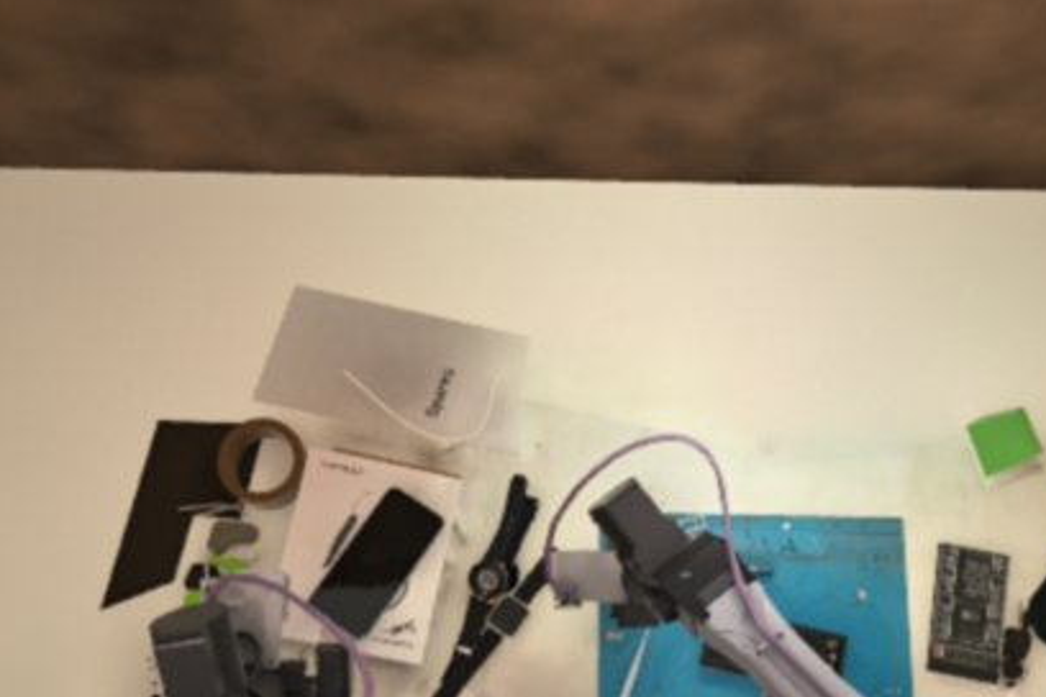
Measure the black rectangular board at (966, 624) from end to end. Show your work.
Real size ~ 14.7 cm
Edge pixels: (961, 678), (974, 548)
Apparent size = sqrt((974 - 961)**2 + (678 - 548)**2) = 131 px
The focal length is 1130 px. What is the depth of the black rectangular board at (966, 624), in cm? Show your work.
Depth = focal length * real size / apparent size = 1130 * 14.7 / 131 = 126.8 cm
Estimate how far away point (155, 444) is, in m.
1.35
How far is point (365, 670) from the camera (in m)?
0.75
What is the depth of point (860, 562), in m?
1.28
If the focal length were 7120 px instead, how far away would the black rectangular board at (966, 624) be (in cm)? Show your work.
Depth = focal length * real size / apparent size = 7120 * 14.7 / 131 = 799.0 cm
